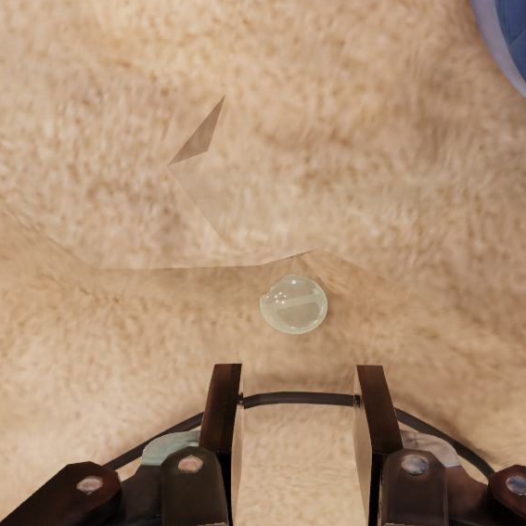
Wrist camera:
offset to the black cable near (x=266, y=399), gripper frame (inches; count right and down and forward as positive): (-0.3, 0.8, 1.2)
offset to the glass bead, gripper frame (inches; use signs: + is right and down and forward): (-0.1, -0.3, 1.4)
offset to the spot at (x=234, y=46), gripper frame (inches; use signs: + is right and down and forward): (-0.6, -3.2, 1.6)
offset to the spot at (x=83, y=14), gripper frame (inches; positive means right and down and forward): (-2.2, -3.5, 1.7)
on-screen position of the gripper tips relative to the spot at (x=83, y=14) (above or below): below
